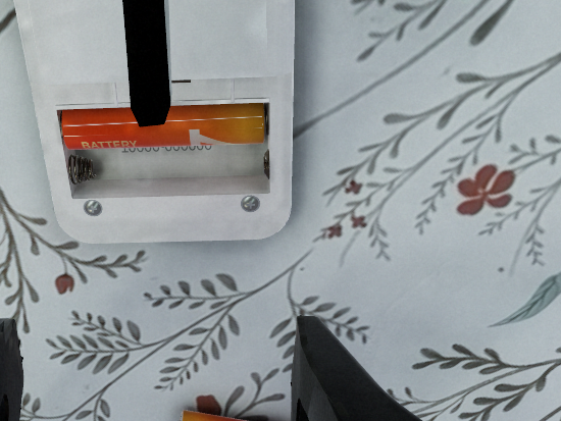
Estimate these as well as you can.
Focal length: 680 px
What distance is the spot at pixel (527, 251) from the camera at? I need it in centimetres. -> 18.2
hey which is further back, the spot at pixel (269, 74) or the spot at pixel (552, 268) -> spot at pixel (552, 268)
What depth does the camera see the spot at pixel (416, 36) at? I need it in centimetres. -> 15.2
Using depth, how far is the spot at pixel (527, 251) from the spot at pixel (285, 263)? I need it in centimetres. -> 6.3
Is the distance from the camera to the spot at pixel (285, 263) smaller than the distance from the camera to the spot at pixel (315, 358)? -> No
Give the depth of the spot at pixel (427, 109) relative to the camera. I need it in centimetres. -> 16.1
